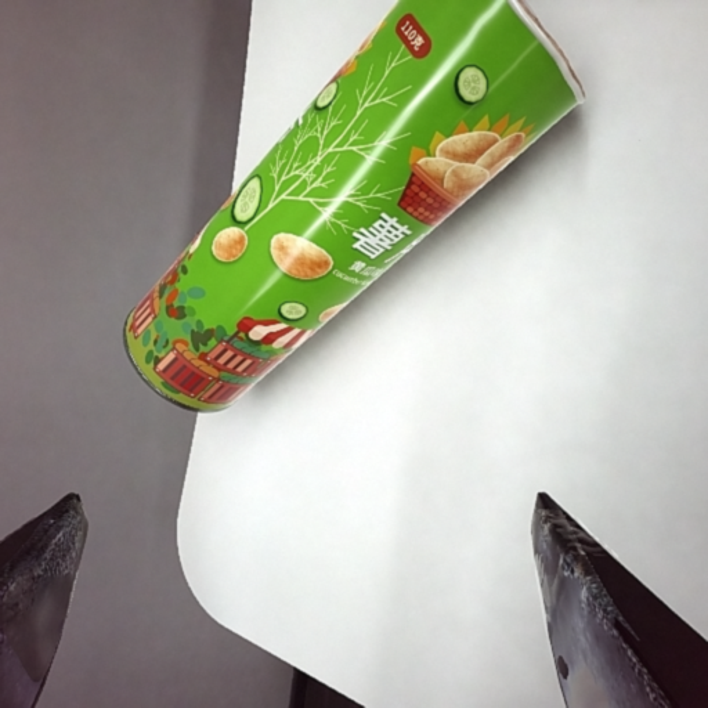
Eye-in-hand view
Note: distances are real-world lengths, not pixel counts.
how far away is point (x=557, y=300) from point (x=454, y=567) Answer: Measured in 3D, the distance from point (x=454, y=567) to point (x=557, y=300) is 12.2 centimetres.
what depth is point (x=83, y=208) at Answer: By my estimate, point (x=83, y=208) is 58.4 centimetres from the camera.
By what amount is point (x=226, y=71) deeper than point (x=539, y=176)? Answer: Compared with point (x=539, y=176), point (x=226, y=71) is farther from the lens by 48.7 centimetres.
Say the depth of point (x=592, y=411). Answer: In this image, the depth of point (x=592, y=411) is roughly 21.0 centimetres.
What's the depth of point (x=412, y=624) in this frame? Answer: The range from the camera to point (x=412, y=624) is 25.4 centimetres.
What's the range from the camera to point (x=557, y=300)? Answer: Measured from the camera, point (x=557, y=300) is 21.6 centimetres away.
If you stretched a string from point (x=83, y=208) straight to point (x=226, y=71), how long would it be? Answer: Going straight from point (x=83, y=208) to point (x=226, y=71) covers 26.8 centimetres.
